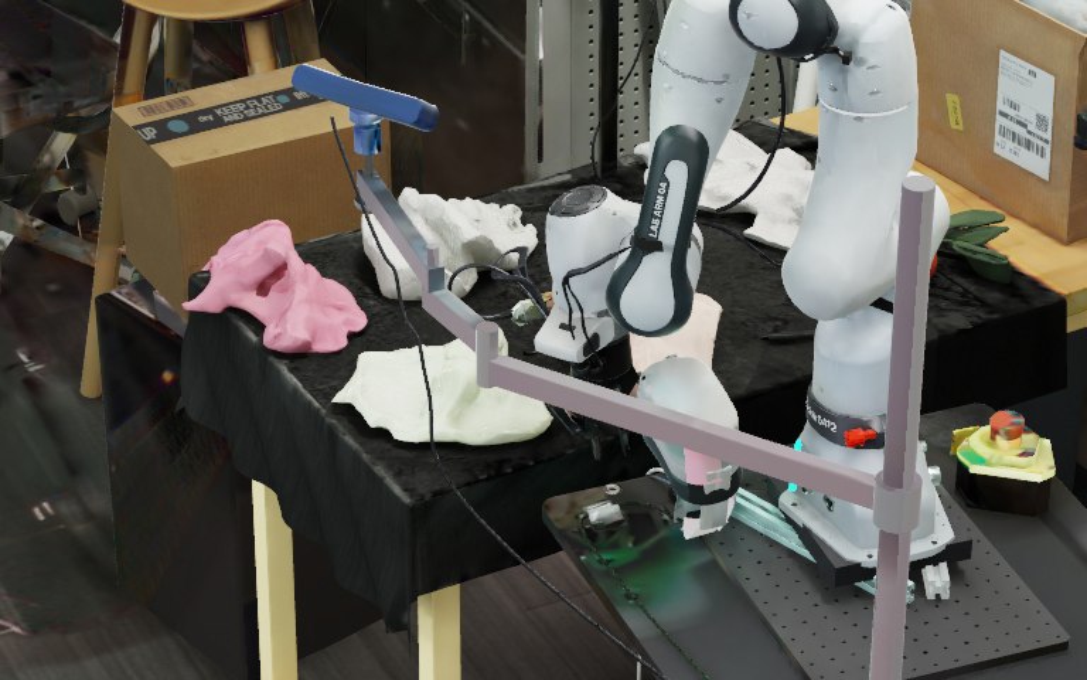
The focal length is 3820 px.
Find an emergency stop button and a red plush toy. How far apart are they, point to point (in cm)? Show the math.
Emergency stop button: at (982, 476), depth ≈ 454.6 cm
Red plush toy: at (957, 240), depth ≈ 494.8 cm
Gap across the image ≈ 29.2 cm
Depth gap = 494.8 - 454.6 = 40.2 cm
Total distance = √(gap across the image² + depth gap²) = √(29.2² + 40.2²) = 49.7 cm
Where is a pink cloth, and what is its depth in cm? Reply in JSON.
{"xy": [251, 257], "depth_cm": 486.6}
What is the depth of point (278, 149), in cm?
541.4
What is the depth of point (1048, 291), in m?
4.931
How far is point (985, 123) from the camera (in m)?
5.085
